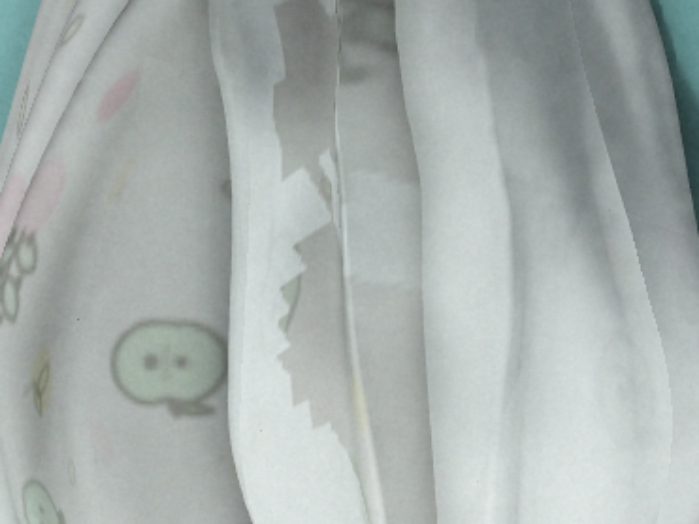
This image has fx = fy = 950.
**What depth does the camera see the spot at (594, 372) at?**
Approximately 152 millimetres.

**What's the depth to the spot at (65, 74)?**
Approximately 169 millimetres.

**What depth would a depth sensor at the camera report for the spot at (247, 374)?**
Approximately 157 millimetres.

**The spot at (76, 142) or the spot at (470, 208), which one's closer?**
The spot at (470, 208).

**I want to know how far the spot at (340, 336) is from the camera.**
Approximately 151 millimetres.

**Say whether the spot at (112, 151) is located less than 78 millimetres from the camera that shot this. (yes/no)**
No.

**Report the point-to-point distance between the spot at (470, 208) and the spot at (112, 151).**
Approximately 70 millimetres.

